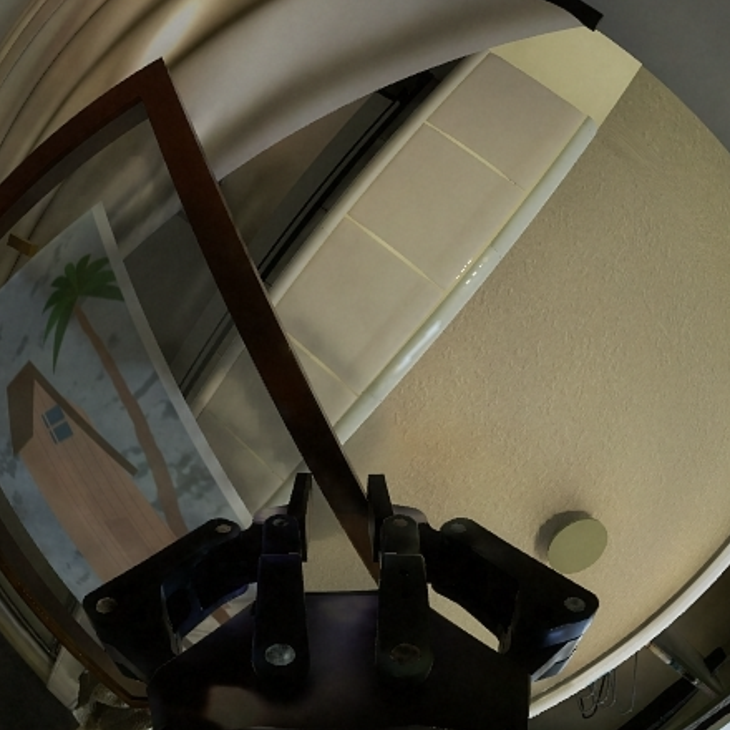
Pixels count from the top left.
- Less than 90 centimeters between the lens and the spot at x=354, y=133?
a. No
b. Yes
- b. Yes
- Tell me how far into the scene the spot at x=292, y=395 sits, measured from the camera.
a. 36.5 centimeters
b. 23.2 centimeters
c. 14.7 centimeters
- c. 14.7 centimeters
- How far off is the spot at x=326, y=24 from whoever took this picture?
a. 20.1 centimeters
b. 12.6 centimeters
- a. 20.1 centimeters
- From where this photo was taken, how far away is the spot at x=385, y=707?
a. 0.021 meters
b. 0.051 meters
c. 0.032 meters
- b. 0.051 meters
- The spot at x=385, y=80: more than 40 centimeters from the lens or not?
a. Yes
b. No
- b. No
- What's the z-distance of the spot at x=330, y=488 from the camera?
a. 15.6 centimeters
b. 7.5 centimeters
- a. 15.6 centimeters
